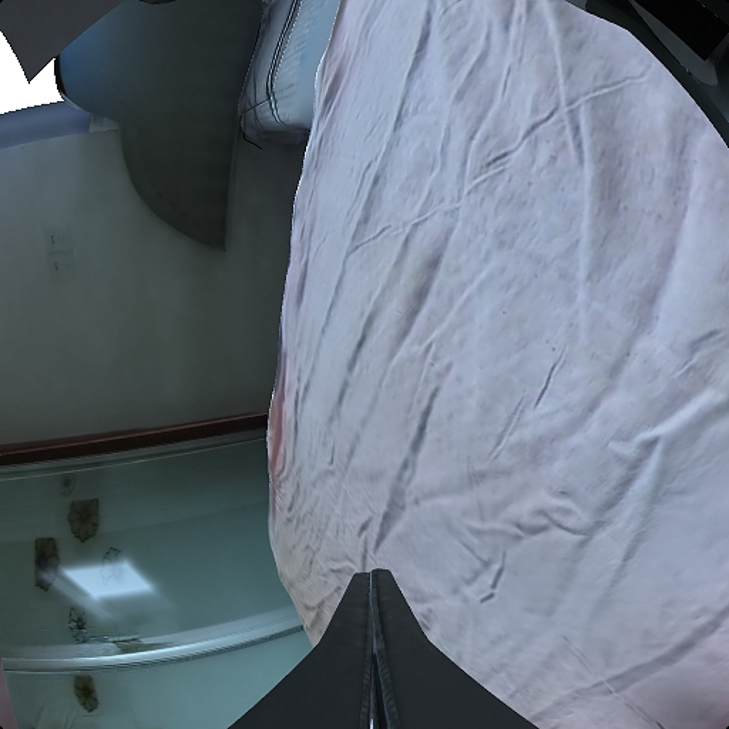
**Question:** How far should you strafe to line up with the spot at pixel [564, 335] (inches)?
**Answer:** Roughly 3 in right for the spot at pixel [564, 335].

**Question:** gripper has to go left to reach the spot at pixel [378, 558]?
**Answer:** No

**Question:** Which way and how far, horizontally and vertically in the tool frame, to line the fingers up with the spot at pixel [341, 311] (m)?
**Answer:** The in-plane displacement from the gripper axis to the spot at pixel [341, 311] amounts to 0.02 m left and 0.06 m up.

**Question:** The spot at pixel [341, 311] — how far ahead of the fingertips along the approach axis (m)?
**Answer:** The spot at pixel [341, 311] is 0.22 m ahead.

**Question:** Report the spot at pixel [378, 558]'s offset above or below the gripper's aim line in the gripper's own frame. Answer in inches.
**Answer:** In the gripper's frame, the vertical correction needed to align with the spot at pixel [378, 558] is 6 in down.

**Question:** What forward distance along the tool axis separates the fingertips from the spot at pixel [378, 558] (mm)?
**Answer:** Estimated 178 mm.

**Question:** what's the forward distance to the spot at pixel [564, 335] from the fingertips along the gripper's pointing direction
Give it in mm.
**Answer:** 60 mm forward.

